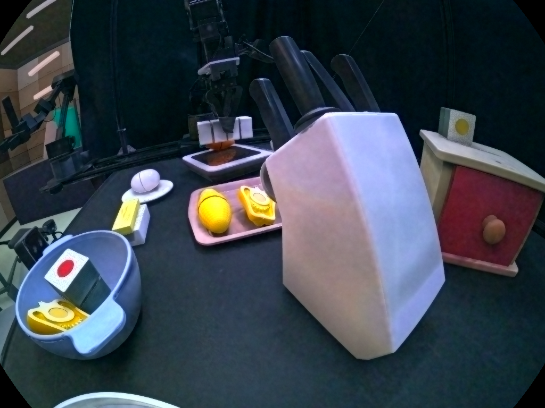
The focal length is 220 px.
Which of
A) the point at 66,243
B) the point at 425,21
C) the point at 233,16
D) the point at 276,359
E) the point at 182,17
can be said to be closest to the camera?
the point at 276,359

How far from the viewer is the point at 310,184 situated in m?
0.105

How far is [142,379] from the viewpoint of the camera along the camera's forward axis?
0.304ft

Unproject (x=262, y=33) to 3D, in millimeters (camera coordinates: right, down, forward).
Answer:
(-39, -646, 645)

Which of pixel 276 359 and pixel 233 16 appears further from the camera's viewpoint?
pixel 233 16

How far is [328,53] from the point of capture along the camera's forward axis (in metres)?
0.644

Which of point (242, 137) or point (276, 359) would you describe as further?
point (242, 137)

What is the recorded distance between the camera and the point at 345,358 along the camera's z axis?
111 mm

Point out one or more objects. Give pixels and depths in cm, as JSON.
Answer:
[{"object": "toy induction cooker", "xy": [209, 166], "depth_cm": 35.8}, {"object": "toy knife", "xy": [269, 115], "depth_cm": 12.6}, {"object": "toy sharpening steel", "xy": [307, 107], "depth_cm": 9.6}, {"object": "grey-green block", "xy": [462, 129], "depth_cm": 17.5}]

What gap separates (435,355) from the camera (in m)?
0.095

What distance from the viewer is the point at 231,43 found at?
278 millimetres

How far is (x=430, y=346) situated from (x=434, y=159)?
0.179 m

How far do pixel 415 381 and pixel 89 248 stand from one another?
0.945 ft

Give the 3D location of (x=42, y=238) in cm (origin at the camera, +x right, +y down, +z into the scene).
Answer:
(-31.8, 4.8, 17.6)

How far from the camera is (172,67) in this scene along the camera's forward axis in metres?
0.633

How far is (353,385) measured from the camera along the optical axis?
0.305 ft

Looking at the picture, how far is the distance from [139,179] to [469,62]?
26.71 inches

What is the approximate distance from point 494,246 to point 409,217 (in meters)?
0.162
